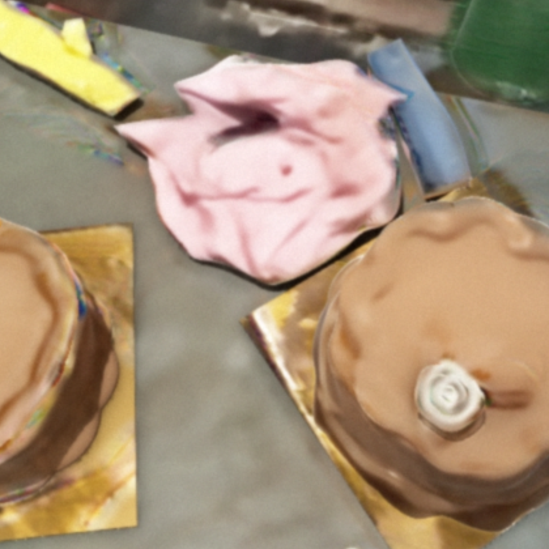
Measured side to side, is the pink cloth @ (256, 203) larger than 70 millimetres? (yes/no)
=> Yes.
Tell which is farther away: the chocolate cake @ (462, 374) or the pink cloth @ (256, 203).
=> The pink cloth is farther.
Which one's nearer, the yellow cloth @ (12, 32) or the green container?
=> Pretty sure it's the yellow cloth.
